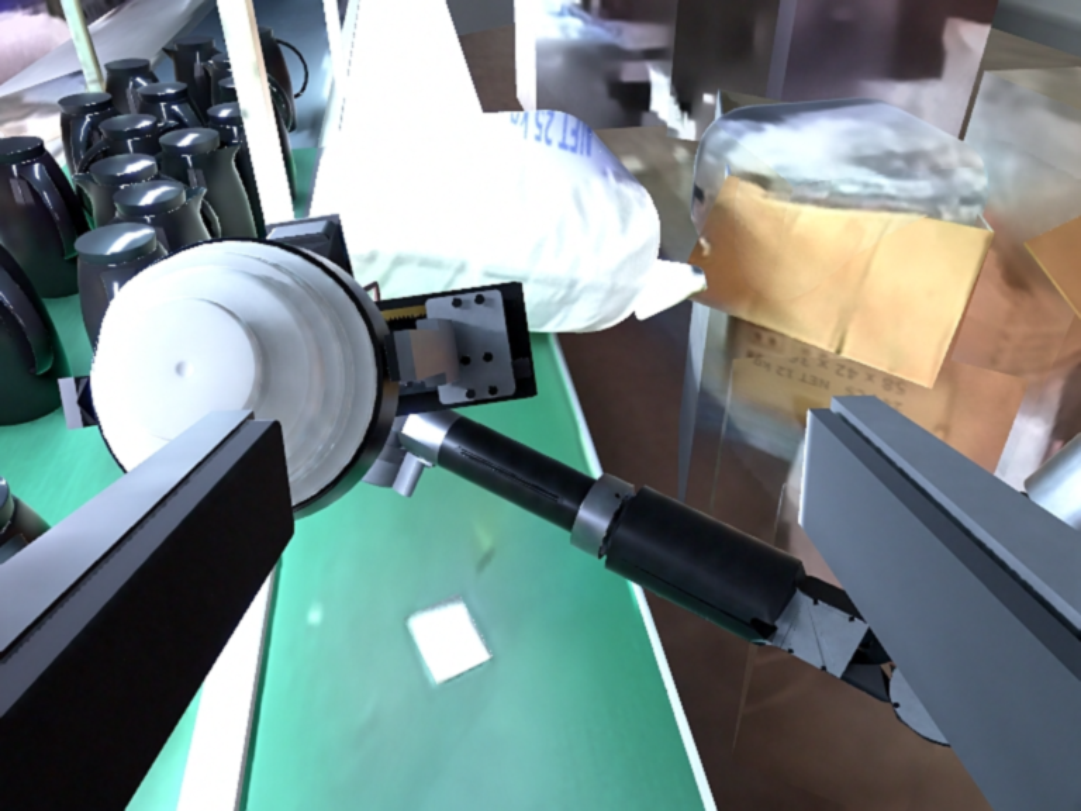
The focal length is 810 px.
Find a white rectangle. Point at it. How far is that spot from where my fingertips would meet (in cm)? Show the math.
Where the fingertips would meet: at (543, 469), depth ≈ 8.0 cm
White rectangle: at (452, 644), depth ≈ 68.6 cm
Ahead = object depth - fingertip depth = 68.6 - 8.0 = 60.6 cm
Right of the fingertips ≈ -7.5 cm
Down from the fingertips ≈ 19.6 cm
Distance = √(ahead² + right² + down²) = √(60.6² + (-7.5)² + 19.6²) = 64.1 cm
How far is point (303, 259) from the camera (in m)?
0.206
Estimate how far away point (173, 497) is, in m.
0.060
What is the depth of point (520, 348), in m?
0.301
